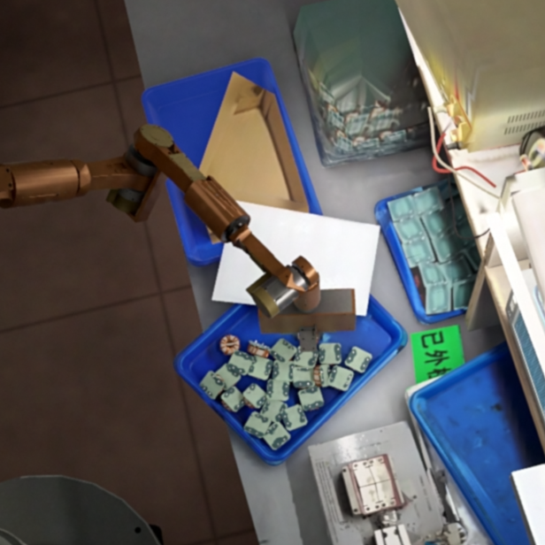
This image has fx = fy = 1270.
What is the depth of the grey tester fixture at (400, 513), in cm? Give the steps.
True size ~ 19.1 cm
Endpoints: (327, 533), (443, 502)
Size in the image = sqrt((443 - 327)**2 + (533 - 502)**2) = 120 px
Depth = focal length * true size / size in the image = 1270 * 19.1 / 120 = 202.1 cm
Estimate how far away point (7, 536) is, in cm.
206.3
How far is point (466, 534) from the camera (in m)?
1.972
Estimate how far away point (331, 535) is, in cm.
198.7
